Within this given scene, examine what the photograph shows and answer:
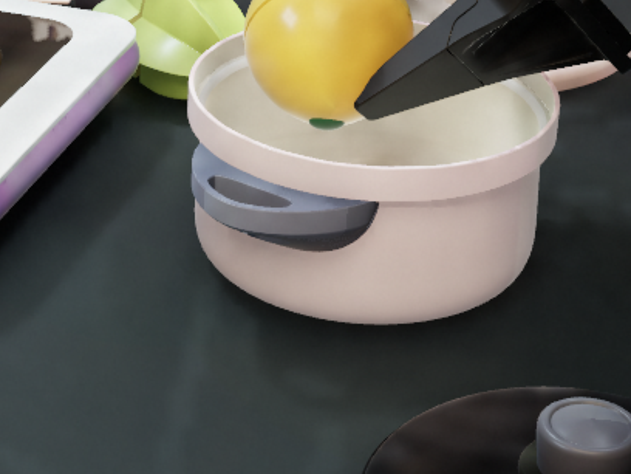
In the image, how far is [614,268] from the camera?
2.131ft

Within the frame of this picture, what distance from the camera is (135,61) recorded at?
2.330ft

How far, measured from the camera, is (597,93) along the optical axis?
77.0 cm

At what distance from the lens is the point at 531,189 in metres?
0.615

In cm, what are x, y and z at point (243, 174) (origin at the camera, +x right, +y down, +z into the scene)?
(-2.1, -1.8, 58.7)

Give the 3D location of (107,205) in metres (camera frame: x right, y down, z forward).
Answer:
(-0.069, -0.011, 0.669)

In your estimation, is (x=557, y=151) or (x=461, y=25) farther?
(x=557, y=151)

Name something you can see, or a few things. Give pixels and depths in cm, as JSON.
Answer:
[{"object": "toy yellow fruit", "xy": [334, 2], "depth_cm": 58.5}]

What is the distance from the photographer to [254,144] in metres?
0.582

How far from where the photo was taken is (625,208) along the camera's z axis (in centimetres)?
68.7

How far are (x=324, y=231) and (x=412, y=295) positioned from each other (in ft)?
0.130

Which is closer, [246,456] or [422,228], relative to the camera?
[246,456]

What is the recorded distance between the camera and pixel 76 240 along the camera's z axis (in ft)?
2.120

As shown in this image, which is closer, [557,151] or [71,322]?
[71,322]

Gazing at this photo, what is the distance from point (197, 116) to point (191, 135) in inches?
4.52

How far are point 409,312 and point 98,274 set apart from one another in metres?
0.100

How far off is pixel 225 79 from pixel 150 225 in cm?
5.4

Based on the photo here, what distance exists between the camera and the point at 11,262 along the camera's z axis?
0.632m
